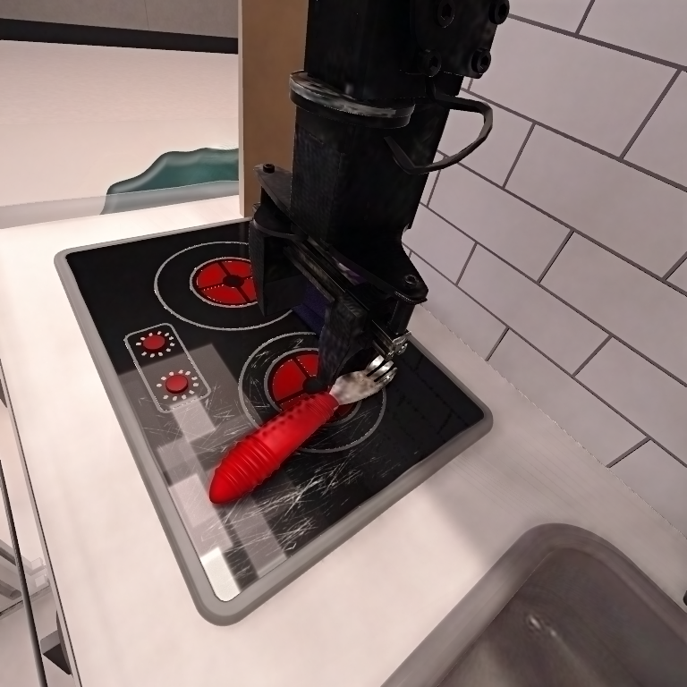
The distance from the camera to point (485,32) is 106 millimeters.
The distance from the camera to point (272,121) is 323 millimeters.
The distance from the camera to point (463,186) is 255 millimeters.
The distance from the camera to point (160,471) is 187 millimeters.
